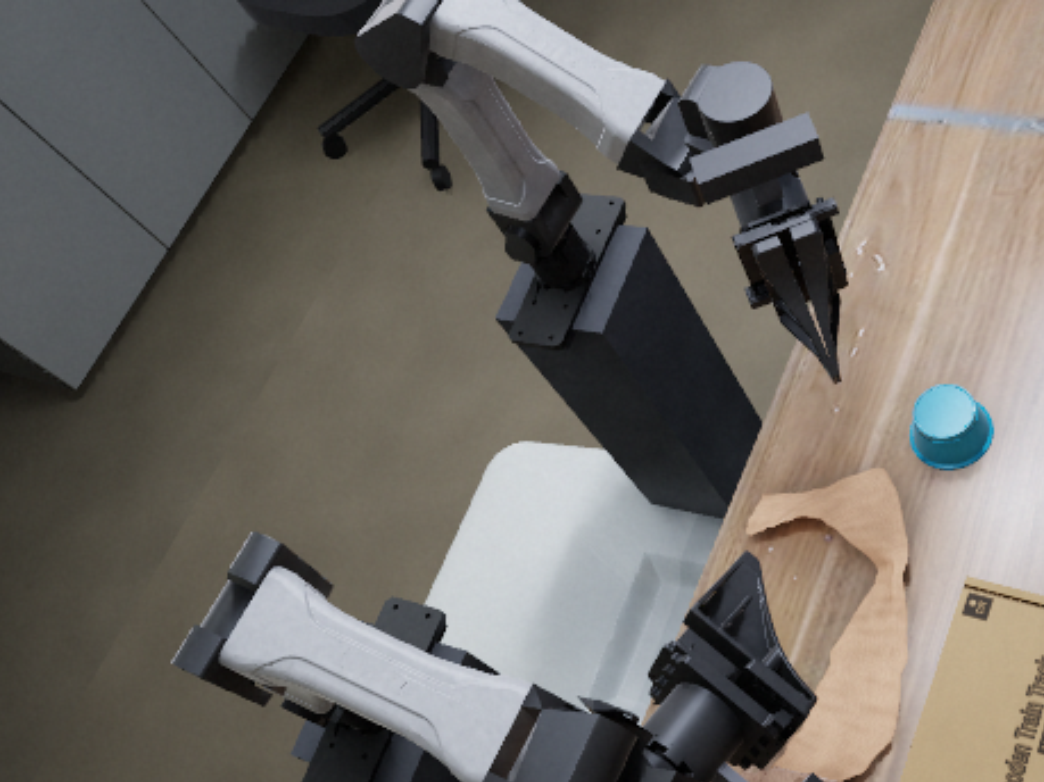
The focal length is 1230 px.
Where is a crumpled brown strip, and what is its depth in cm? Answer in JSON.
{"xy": [849, 678], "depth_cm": 102.9}
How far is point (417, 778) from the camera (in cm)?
112.8
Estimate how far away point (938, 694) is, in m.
0.938
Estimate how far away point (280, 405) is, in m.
2.626
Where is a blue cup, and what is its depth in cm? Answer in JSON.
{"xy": [947, 426], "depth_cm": 107.2}
